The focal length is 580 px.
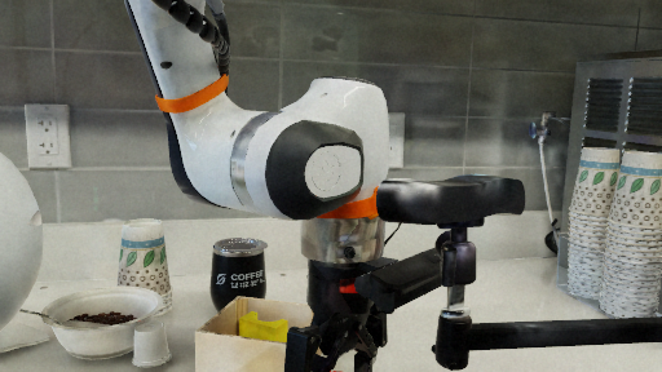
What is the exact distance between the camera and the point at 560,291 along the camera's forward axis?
3.551 feet

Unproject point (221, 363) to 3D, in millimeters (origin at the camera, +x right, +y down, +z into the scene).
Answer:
(-133, 217, 702)

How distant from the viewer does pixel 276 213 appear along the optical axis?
49.1 cm

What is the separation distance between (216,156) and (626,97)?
85.4 centimetres

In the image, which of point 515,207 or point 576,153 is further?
point 576,153

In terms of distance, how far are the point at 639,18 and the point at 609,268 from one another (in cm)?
65.3

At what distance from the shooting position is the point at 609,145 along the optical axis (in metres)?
1.098

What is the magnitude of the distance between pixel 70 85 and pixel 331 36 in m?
0.487

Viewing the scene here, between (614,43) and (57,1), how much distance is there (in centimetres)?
114.0

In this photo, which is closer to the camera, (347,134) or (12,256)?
(12,256)

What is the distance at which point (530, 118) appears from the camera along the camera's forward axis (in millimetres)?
1258

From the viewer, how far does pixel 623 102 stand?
1060mm

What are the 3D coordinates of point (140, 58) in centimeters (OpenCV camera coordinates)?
(-34.5, -23.0, 104.1)

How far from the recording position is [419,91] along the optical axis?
1.184m

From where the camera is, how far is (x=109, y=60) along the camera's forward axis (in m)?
1.028

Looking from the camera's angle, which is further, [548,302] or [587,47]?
[587,47]

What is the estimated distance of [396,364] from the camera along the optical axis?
77.0cm

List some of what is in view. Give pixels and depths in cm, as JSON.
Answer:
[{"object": "small white coffee pod", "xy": [149, 341], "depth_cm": 73.4}, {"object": "white bowl", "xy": [141, 300], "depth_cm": 85.0}, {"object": "clear lid", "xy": [223, 246], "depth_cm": 91.4}]
